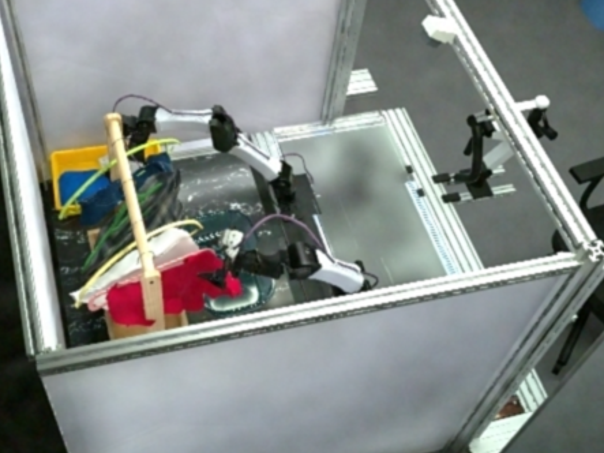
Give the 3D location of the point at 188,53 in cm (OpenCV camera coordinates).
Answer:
(-36.6, -55.8, 259.5)

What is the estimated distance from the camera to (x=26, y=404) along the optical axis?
3.061 m

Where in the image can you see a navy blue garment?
[111, 193]

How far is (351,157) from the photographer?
116.00 inches

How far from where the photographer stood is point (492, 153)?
2822 millimetres

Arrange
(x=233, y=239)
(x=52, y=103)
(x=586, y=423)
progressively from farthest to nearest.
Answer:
1. (x=52, y=103)
2. (x=586, y=423)
3. (x=233, y=239)

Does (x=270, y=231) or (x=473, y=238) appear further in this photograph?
(x=473, y=238)

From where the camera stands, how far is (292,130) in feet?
9.872

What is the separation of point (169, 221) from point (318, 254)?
60.5 cm

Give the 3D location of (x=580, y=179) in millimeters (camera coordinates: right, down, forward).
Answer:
(1045, -177, 3100)

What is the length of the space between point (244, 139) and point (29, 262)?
1.227 metres

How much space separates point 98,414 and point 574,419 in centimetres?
120.6

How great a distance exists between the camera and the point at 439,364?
1885 millimetres

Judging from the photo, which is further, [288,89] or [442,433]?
[288,89]

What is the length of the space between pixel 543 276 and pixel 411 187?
1.329 meters

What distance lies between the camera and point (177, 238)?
2.186 metres

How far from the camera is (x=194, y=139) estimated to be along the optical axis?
2941 mm

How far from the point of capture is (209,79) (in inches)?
106.98
